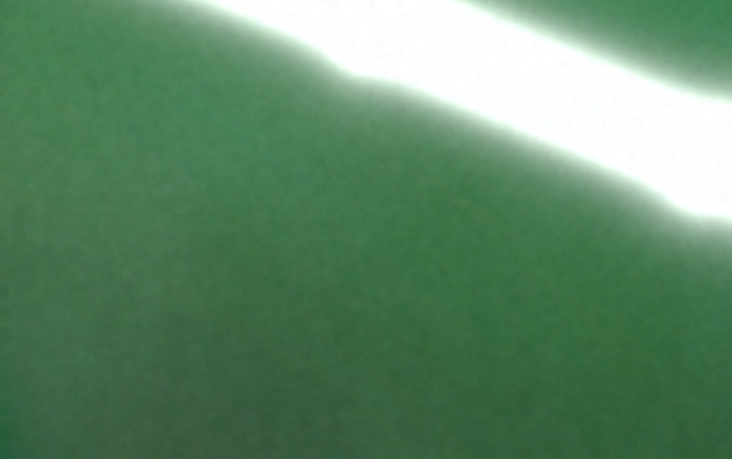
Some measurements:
straight-line distance the surface at (625, 355) to the surface at (497, 208) = 3.2 cm
the surface at (345, 224) depth value = 19.5 cm
the surface at (625, 355) range from camera = 19.2 cm
